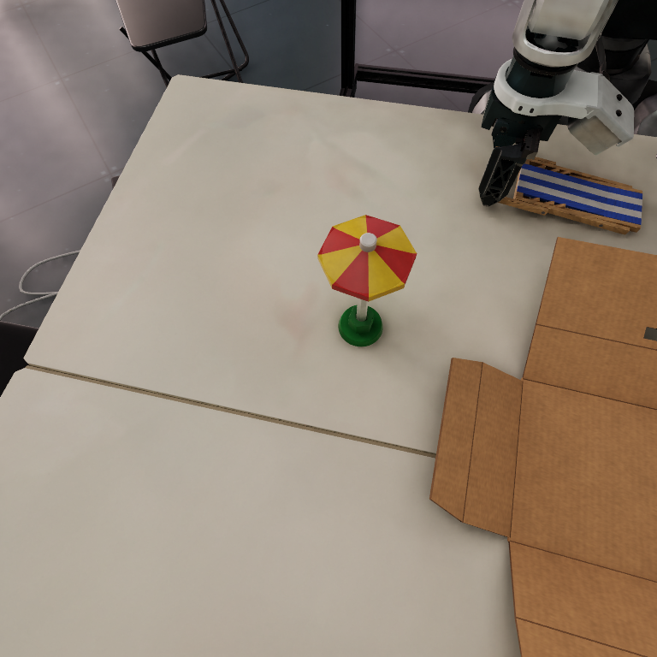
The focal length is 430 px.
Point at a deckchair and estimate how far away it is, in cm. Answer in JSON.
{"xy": [540, 180], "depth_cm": 44.8}
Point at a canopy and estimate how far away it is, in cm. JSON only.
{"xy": [353, 257], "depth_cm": 28.4}
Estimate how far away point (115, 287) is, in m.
0.427
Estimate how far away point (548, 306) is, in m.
0.367
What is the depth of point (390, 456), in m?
0.351
